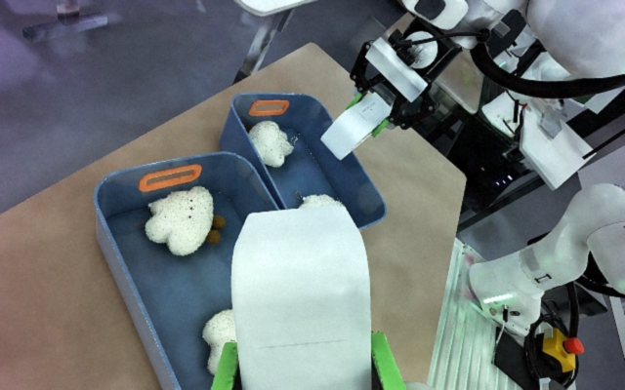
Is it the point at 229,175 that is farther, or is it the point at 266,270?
the point at 229,175

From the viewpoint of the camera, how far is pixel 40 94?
4.681ft

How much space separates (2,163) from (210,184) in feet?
3.893

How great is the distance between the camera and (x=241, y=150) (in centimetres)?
53.5

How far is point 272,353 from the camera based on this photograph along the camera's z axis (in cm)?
11.7

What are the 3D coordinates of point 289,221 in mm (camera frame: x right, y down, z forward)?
(-10, 11, 142)

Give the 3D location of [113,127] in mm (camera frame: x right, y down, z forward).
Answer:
(-879, -300, 1515)

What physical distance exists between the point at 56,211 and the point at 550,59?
197.8cm

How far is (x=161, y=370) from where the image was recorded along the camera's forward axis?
33.9cm

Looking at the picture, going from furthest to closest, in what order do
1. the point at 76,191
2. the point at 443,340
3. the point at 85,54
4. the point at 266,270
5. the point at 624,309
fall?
1. the point at 85,54
2. the point at 624,309
3. the point at 443,340
4. the point at 76,191
5. the point at 266,270

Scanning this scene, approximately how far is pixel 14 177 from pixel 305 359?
1526mm

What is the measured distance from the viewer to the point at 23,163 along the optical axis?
1255 millimetres

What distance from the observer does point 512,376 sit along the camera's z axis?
33.76 inches

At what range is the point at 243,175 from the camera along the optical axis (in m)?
0.497

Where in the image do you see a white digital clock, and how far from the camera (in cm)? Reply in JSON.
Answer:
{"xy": [325, 342], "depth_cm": 11.7}

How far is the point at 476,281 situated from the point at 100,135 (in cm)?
153.5

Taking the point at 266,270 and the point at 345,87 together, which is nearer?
the point at 266,270

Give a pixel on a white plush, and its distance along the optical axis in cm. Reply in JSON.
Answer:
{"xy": [178, 229], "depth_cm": 42.7}

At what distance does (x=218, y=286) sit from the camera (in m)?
0.454
